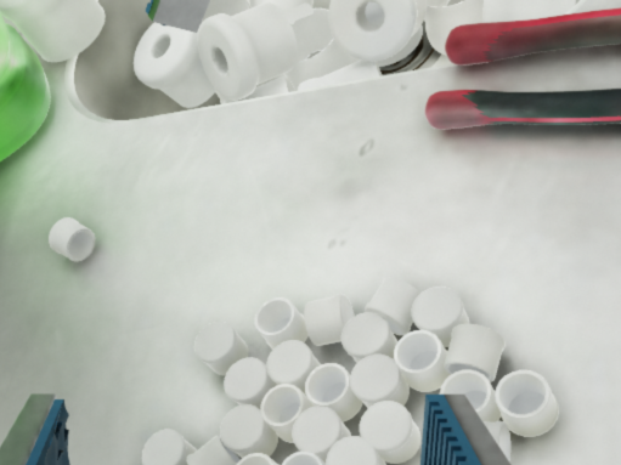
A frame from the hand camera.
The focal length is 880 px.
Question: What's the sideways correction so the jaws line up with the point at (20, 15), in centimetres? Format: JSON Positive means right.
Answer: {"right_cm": -13.9}

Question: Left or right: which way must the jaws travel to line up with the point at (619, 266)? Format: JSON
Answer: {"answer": "right"}

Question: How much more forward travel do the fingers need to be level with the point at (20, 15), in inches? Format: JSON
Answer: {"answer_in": 16.1}

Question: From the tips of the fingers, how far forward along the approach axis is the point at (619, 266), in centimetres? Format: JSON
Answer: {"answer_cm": 15.1}

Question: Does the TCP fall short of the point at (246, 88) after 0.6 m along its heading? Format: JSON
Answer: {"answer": false}

